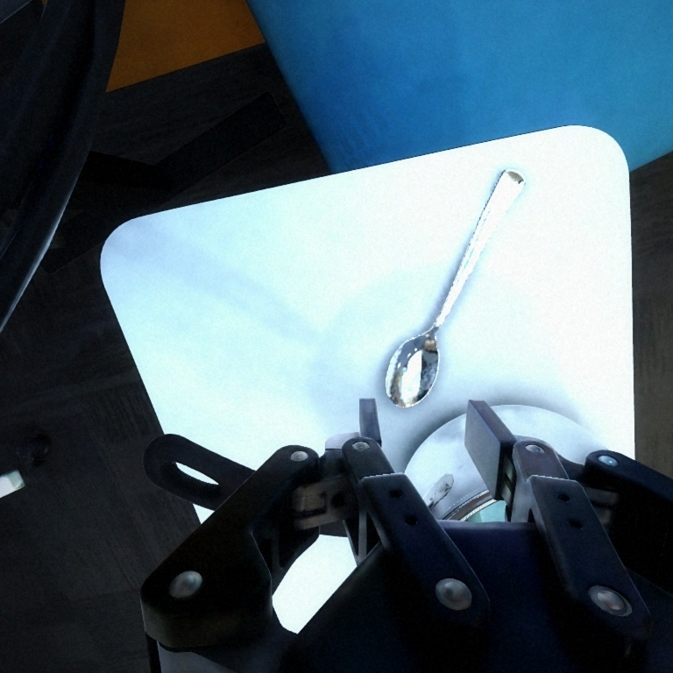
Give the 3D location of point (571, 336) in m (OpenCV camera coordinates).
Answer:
(0.169, 0.000, 0.285)

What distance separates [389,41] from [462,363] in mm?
317

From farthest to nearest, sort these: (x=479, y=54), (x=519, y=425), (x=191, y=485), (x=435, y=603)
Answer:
1. (x=479, y=54)
2. (x=519, y=425)
3. (x=191, y=485)
4. (x=435, y=603)

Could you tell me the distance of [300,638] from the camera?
67mm

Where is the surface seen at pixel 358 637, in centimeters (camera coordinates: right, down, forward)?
(0.4, 5.0, 6.6)

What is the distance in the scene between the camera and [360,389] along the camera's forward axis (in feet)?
0.987

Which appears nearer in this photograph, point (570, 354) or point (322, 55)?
point (570, 354)

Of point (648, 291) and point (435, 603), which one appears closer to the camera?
point (435, 603)

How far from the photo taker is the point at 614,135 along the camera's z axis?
1.343 ft

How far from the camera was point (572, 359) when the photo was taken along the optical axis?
0.951 feet

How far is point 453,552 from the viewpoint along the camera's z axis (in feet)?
0.245

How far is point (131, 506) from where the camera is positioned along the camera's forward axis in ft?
3.581

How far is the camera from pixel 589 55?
0.379 meters

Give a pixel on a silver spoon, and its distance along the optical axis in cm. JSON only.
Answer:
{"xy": [418, 378], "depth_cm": 29.0}

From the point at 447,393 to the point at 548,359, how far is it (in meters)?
0.076

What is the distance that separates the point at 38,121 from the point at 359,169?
0.223 m

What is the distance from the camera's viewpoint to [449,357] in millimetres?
292

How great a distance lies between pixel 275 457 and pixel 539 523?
68mm
